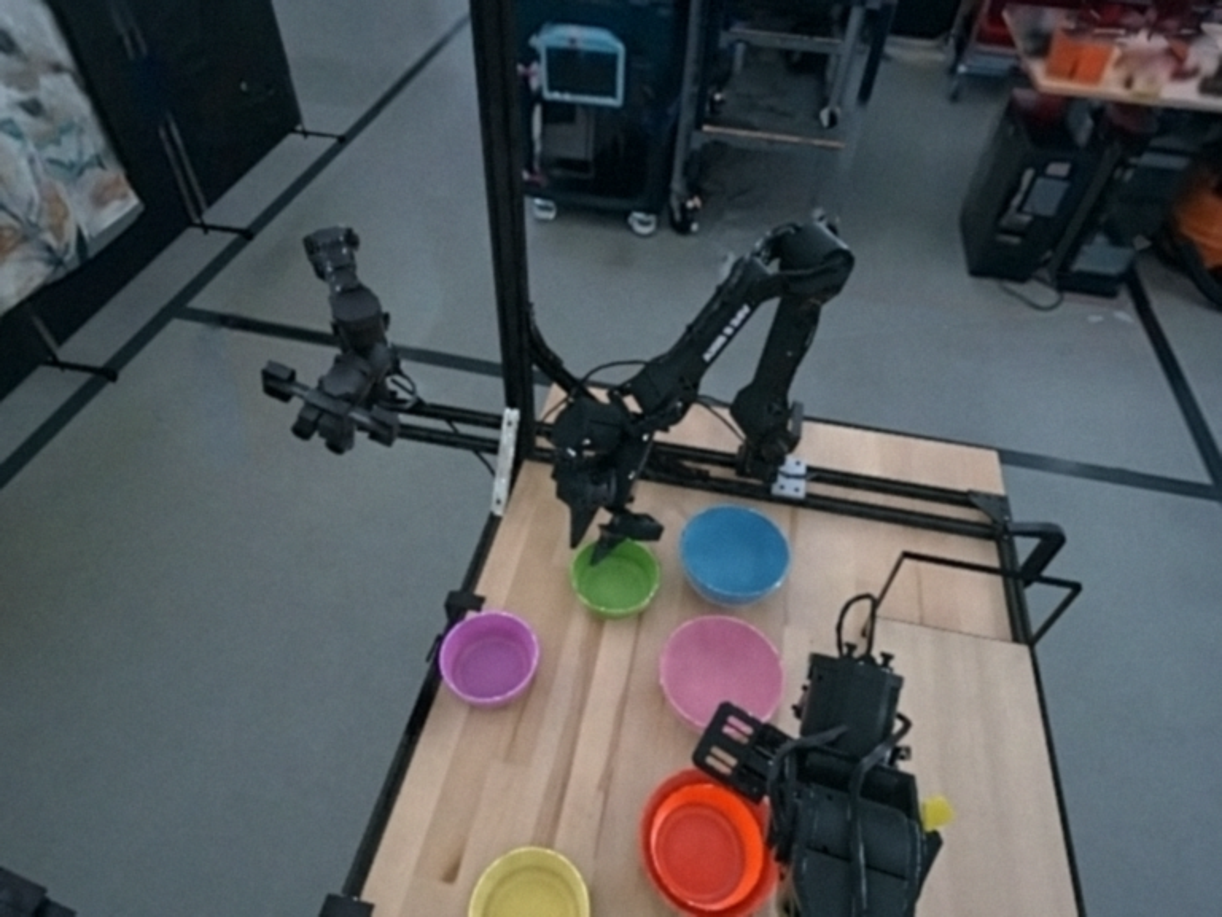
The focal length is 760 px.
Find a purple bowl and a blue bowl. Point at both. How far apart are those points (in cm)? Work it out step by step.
Purple bowl: at (503, 656), depth ≈ 97.2 cm
Blue bowl: at (723, 543), depth ≈ 108.7 cm
Offset in the image plane ≈ 32.6 cm
Depth offset = 108.7 - 97.2 = 11.5 cm
Straight-line distance = √(offset in the image plane² + depth offset²) = √(32.6² + 11.5²) = 34.6 cm
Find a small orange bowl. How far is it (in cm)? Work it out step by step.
Location: (705, 862)
Edges: (651, 846), (762, 846)
Apparent size = 762 - 651 = 111 px
True size ≈ 11.7 cm
Distance = focal length · true size / apparent size = 760 · 11.7 / 111 = 80.1 cm
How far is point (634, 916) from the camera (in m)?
0.786
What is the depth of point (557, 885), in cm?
79.9
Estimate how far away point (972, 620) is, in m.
1.035
